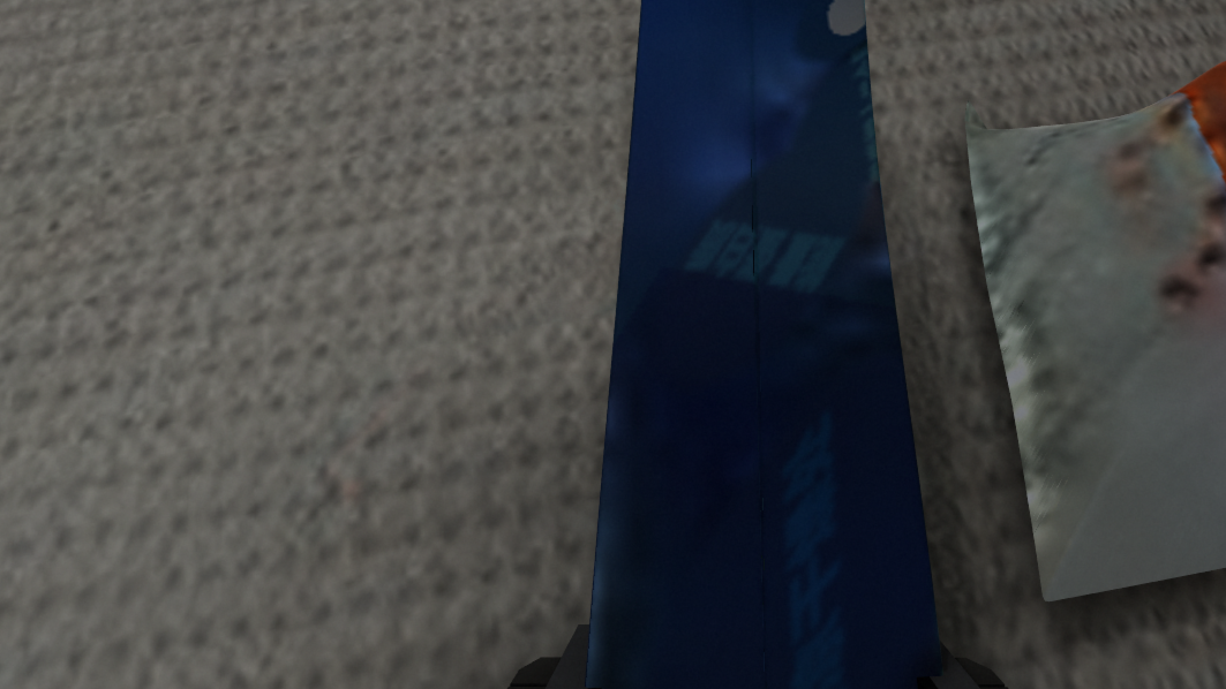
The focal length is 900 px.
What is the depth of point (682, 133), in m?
0.143
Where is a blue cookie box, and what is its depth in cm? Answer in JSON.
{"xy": [813, 663], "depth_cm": 10.9}
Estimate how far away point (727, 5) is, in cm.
15.6
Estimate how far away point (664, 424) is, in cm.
12.1
